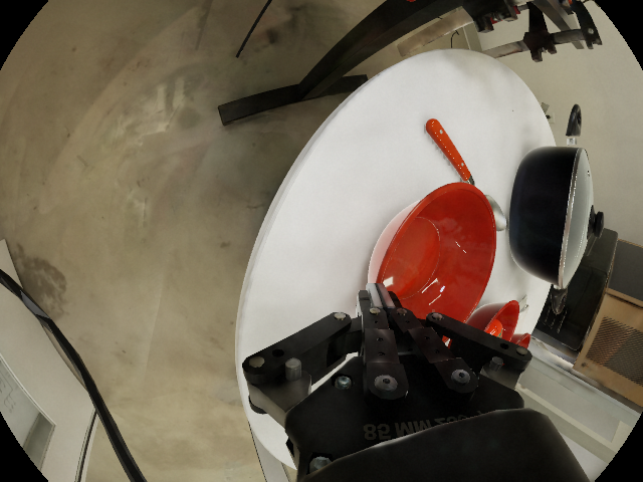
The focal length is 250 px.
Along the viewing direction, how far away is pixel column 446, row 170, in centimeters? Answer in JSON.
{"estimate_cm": 24.6}
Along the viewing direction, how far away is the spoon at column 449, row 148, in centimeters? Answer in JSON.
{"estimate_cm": 22.7}
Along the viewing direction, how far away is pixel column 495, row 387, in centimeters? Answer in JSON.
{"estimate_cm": 6.5}
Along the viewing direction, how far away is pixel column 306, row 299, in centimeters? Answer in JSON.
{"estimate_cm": 21.4}
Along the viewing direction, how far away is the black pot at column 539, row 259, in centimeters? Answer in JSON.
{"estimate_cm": 28.1}
